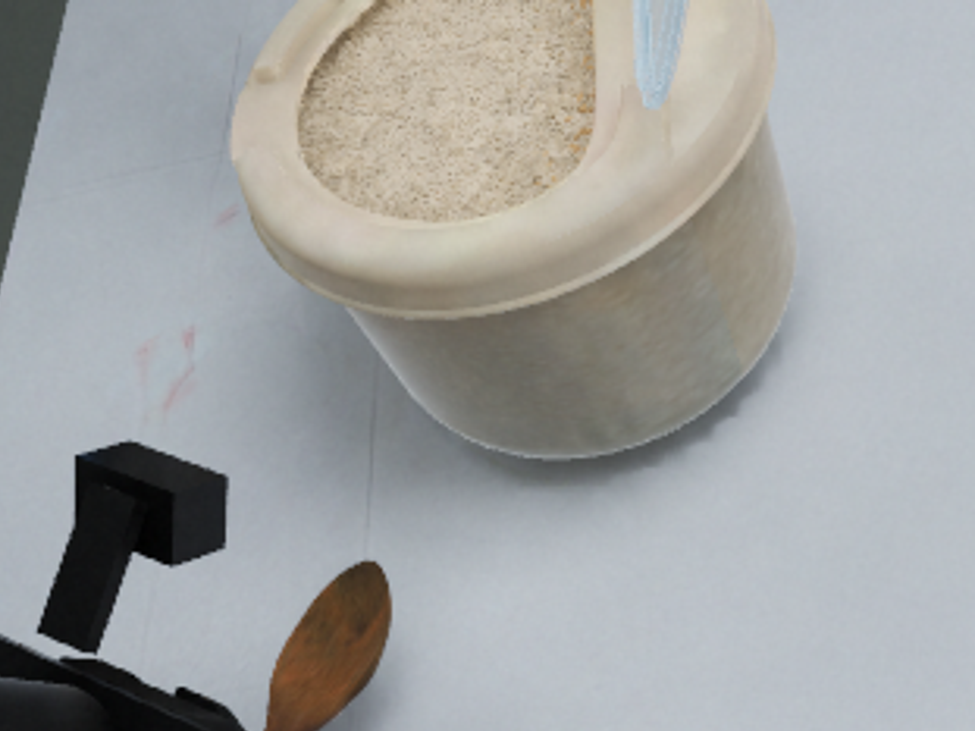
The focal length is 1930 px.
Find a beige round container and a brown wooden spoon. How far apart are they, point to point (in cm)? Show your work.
Beige round container: pixel (474, 318), depth ≈ 67.7 cm
Brown wooden spoon: pixel (318, 669), depth ≈ 70.1 cm
Gap in the image plane ≈ 13.9 cm
Depth gap = 70.1 − 67.7 = 2.4 cm
Distance = √(gap in the image plane² + depth gap²) = √(13.9² + 2.4²) = 14.1 cm
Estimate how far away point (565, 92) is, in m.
0.706
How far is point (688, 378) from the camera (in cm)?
73.3
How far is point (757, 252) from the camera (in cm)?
72.8
